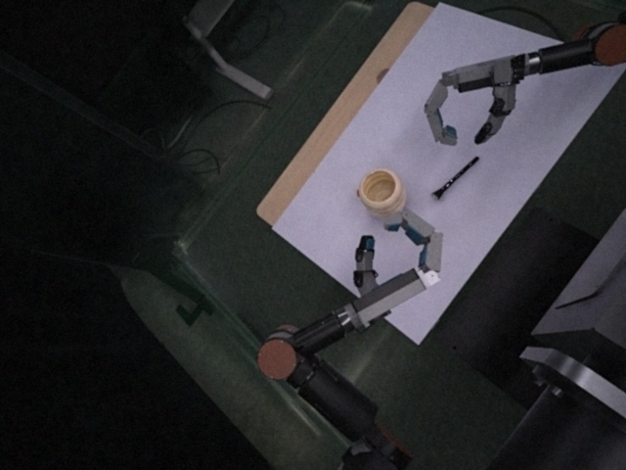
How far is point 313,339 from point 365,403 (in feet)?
0.508

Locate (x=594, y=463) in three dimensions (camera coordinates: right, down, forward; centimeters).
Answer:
(22.7, 18.4, 30.8)

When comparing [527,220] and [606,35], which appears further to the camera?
[527,220]

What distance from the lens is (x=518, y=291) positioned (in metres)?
1.134

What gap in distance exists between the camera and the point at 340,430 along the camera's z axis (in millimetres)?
649

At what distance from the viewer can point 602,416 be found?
0.998 ft

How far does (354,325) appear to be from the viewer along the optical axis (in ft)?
2.027

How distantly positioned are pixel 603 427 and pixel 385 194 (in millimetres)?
725

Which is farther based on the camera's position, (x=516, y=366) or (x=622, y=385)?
(x=516, y=366)

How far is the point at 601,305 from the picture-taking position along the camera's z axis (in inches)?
12.34

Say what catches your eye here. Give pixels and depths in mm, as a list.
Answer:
- cream ribbed cup [377,187]: 1000 mm
- black makeup brush [438,195]: 927 mm

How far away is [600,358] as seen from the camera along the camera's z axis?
1.174 ft

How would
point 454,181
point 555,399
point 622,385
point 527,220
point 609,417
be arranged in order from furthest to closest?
point 527,220, point 454,181, point 555,399, point 622,385, point 609,417

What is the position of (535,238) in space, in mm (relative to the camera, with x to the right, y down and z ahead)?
(674, 10, 1154)

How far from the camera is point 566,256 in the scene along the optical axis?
3.654ft

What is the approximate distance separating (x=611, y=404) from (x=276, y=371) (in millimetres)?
456

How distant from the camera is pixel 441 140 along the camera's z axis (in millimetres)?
792

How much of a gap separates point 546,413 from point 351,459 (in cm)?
35.3
